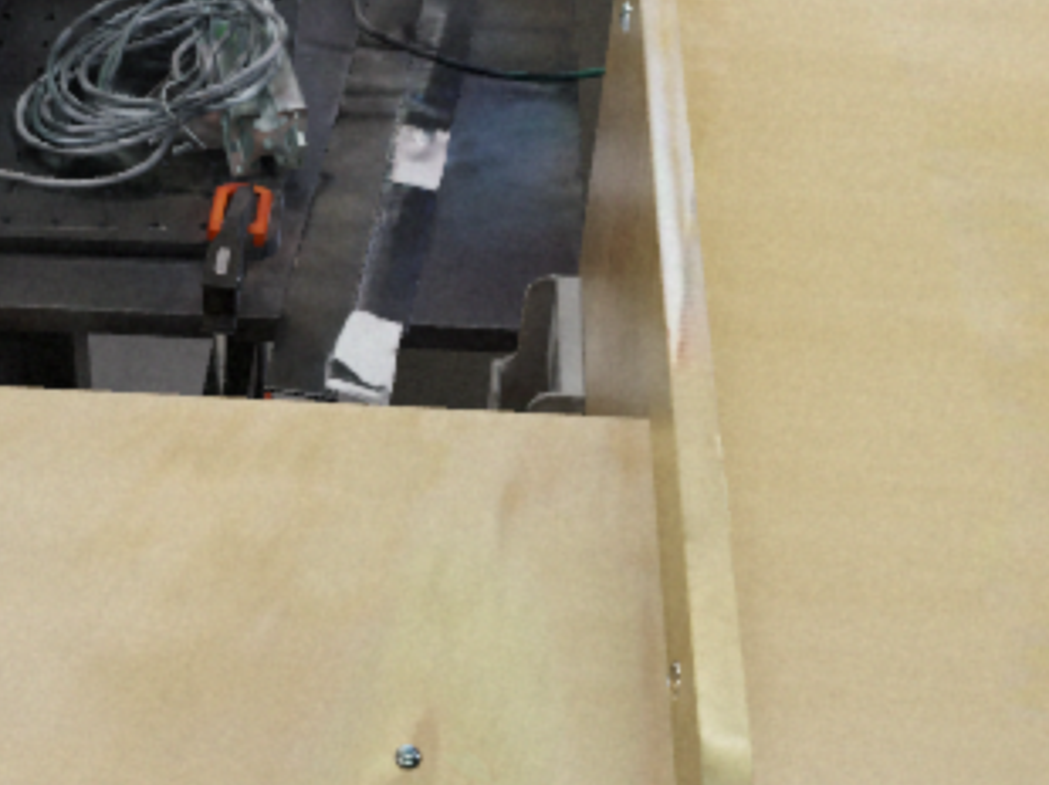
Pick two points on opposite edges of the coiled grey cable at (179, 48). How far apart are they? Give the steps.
Physical span: about 14.9 cm
Opposite edges: (14, 114), (273, 11)
Span in pixels = sqrt((273 - 14)^2 + (114 - 11)^2) = 279 px
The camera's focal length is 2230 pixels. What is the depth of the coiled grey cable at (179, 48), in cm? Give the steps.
Depth = focal length * physical span / span in pixels = 2230 * 14.9 / 279 = 119.1 cm
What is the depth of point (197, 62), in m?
1.142
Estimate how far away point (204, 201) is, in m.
1.134
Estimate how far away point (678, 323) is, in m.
0.621
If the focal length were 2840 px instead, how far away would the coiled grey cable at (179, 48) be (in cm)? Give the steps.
Depth = focal length * physical span / span in pixels = 2840 * 14.9 / 279 = 151.7 cm
